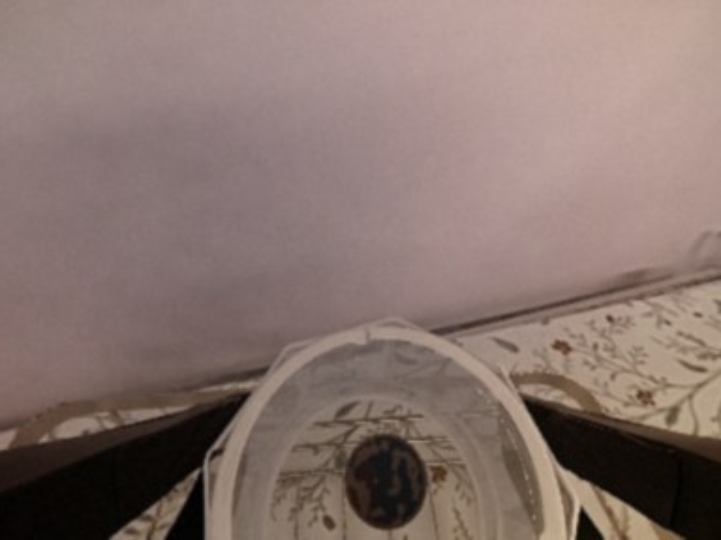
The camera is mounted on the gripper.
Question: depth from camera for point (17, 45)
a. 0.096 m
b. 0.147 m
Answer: b

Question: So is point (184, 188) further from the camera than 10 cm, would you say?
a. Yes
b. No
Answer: a

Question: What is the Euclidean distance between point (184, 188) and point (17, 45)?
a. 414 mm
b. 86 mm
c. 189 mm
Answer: b

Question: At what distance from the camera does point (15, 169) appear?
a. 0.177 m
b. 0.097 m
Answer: a

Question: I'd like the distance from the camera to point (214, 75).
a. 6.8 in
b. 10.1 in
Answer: a

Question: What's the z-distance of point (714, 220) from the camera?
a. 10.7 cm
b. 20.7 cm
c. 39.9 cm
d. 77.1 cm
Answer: c

